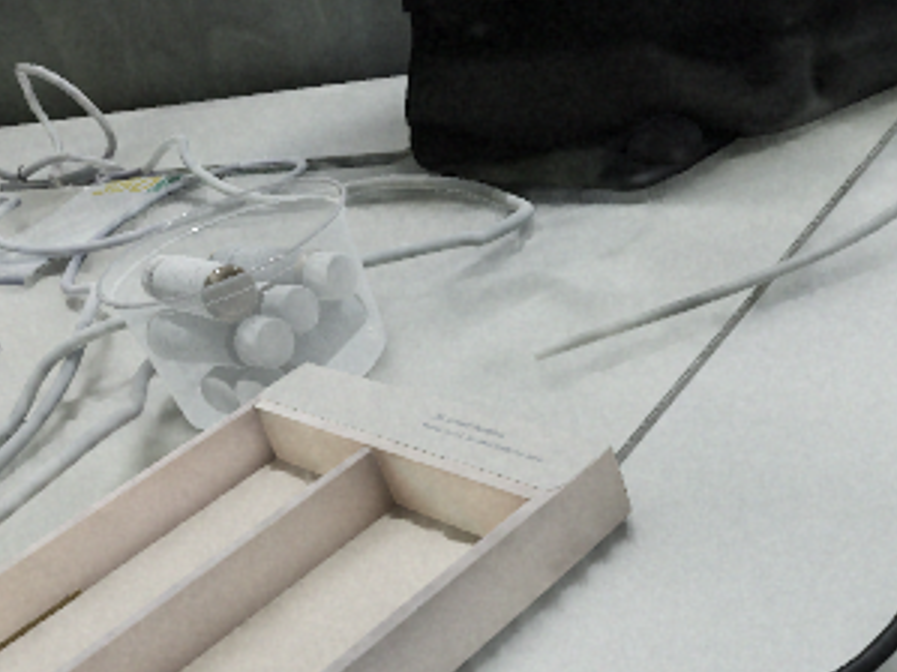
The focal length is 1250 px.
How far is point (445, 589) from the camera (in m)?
0.35
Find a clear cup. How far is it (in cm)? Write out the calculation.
Pixel: (334, 301)
Opposite edges: (138, 340), (362, 262)
Size in the image = sqrt((362 - 138)^2 + (340 - 262)^2) = 237 px
Actual size ≈ 10.0 cm
Depth = focal length * actual size / size in the image = 1250 * 10.0 / 237 = 52.7 cm
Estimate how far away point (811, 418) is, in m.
0.42
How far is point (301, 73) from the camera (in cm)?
108.0
